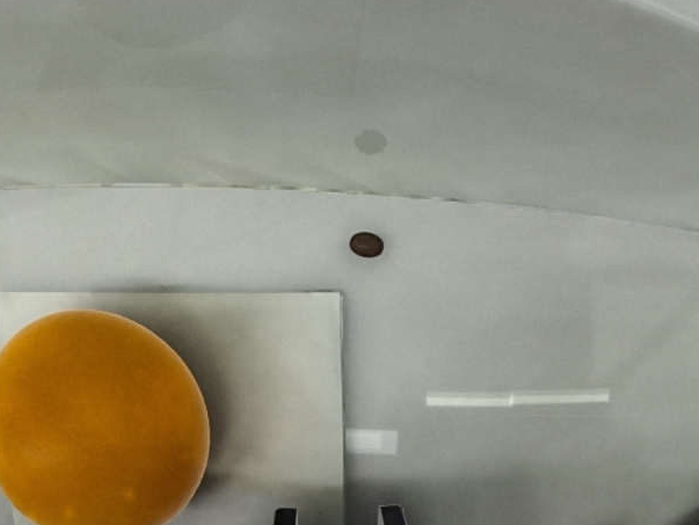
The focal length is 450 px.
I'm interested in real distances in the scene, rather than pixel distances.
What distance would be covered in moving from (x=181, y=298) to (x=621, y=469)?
16.6 centimetres

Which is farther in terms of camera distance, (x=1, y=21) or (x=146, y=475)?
(x=146, y=475)

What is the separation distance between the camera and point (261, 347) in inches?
5.20

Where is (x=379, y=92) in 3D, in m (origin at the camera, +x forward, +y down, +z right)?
(0.078, -0.031, 0.006)

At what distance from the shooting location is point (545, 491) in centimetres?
13.2

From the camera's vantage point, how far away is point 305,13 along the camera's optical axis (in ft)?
0.184

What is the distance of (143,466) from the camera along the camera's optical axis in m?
0.083

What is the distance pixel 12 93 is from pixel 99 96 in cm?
2.0

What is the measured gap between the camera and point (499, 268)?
0.464 feet

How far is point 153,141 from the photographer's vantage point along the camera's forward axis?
0.103 meters

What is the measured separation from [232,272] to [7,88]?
8.5 cm

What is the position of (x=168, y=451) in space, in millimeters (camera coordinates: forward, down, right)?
(90, 42, -40)

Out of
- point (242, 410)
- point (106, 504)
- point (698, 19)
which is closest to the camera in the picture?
point (698, 19)

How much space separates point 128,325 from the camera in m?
0.102

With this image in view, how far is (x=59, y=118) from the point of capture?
85 mm

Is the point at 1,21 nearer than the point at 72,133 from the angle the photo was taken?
Yes

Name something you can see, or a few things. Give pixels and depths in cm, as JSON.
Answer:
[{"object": "loose coffee bean", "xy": [362, 240], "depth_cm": 13.5}, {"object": "orange fruit", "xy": [109, 451], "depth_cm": 7.8}]
